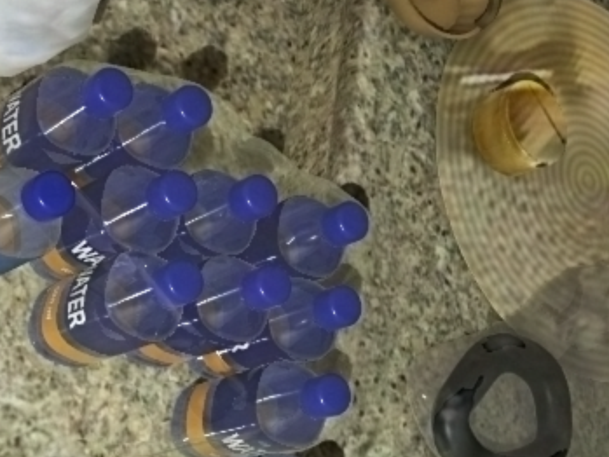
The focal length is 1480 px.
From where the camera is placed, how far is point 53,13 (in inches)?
40.10

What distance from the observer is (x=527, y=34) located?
134.2 cm

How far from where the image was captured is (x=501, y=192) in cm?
127.2

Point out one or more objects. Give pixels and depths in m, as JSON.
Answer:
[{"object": "dark grey ring", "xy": [482, 414], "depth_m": 1.161}]

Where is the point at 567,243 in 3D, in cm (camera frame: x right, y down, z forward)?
(23.3, 1.3, 130.8)

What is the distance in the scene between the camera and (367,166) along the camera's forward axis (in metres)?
1.19

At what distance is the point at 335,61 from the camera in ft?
4.16

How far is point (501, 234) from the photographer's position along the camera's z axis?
1.26 metres

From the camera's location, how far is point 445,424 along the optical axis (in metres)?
1.14

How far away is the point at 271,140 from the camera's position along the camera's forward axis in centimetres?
129.0
